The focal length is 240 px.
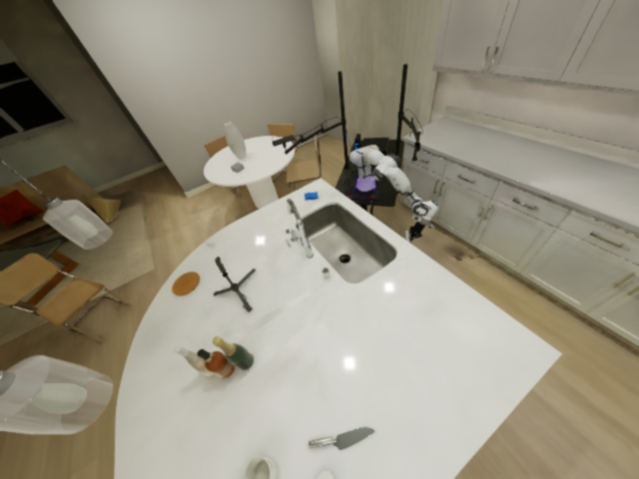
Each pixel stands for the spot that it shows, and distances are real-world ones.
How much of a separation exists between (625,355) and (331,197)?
2446 mm

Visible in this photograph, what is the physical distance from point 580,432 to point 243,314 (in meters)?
2.234

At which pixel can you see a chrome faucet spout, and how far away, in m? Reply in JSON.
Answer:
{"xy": [292, 207], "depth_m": 1.359}

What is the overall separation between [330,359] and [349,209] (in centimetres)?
109.8

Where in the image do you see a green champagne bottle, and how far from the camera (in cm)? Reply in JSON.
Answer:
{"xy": [236, 358], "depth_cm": 105.9}

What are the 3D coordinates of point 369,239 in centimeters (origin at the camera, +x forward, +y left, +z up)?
(175.8, -37.3, 0.4)

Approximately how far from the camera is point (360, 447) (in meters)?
0.914

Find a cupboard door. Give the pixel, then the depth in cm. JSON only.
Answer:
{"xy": [500, 226], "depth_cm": 209.1}

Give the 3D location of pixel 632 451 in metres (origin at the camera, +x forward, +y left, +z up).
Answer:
(1.413, -1.862, -1.262)

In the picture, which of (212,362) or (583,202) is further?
(583,202)

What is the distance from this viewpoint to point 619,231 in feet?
4.770

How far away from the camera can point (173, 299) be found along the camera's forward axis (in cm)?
152.4

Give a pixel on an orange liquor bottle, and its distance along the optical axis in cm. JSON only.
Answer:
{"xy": [217, 367], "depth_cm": 105.7}

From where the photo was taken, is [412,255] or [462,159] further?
[462,159]

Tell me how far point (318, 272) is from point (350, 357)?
0.529 metres

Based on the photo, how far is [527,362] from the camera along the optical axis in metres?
1.014

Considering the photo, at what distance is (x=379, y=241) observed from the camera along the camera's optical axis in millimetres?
1660

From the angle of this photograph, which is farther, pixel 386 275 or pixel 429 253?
pixel 429 253

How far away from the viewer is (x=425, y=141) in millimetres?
2362

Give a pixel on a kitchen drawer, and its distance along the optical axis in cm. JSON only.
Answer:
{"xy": [466, 178], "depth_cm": 212.6}

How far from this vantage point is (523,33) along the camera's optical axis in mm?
1591

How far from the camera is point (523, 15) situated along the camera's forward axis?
61.05 inches
